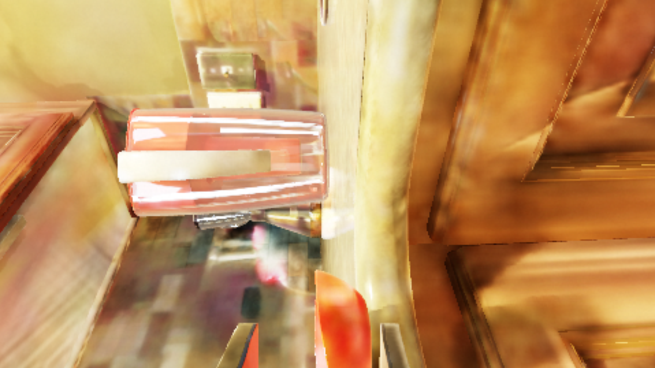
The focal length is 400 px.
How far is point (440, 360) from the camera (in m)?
0.236
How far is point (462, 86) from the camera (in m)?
0.217
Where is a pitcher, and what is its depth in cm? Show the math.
Location: (264, 159)
Edge pixels: (117, 162), (329, 162)
Apparent size = 329 - 117 = 212 px
True size ~ 23.2 cm
Depth = focal length * true size / apparent size = 400 * 23.2 / 212 = 43.8 cm
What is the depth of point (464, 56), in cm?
20.8
